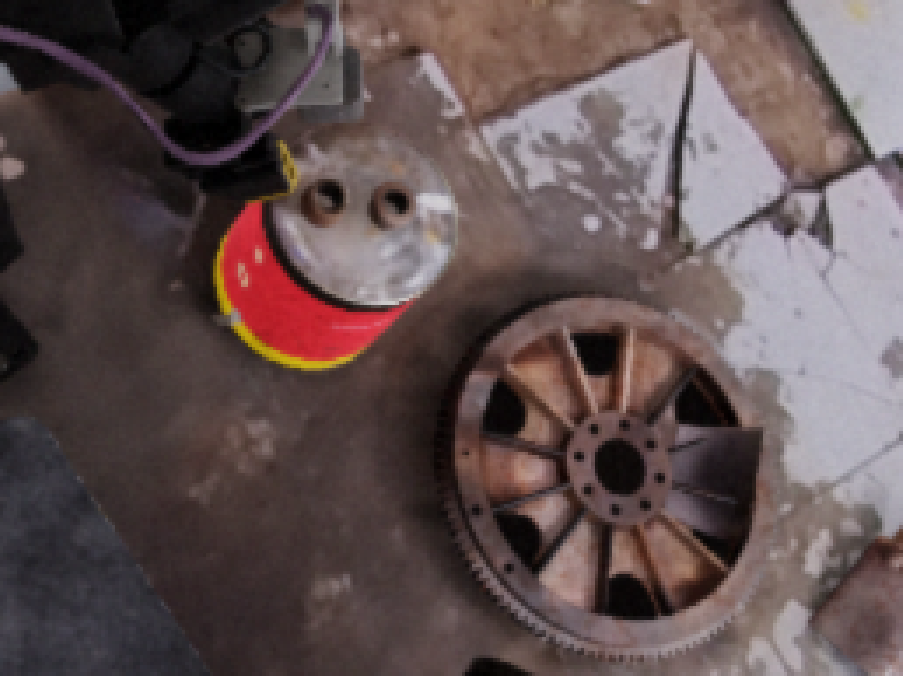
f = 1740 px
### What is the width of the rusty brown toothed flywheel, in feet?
1.0

